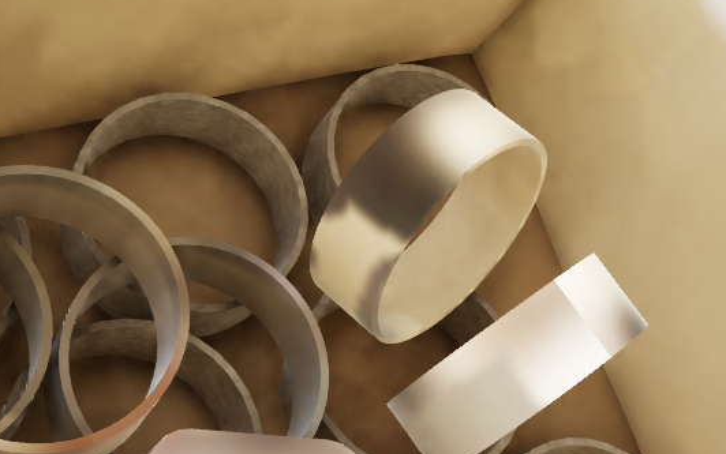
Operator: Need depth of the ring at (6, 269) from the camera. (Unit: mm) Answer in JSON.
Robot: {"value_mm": 382}
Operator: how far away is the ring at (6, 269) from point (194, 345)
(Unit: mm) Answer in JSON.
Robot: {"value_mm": 65}
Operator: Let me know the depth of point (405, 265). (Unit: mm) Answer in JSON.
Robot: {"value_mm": 445}
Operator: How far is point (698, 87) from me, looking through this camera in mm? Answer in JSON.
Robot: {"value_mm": 437}
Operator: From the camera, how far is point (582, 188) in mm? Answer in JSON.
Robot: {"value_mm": 498}
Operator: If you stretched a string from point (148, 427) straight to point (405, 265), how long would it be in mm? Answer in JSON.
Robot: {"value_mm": 105}
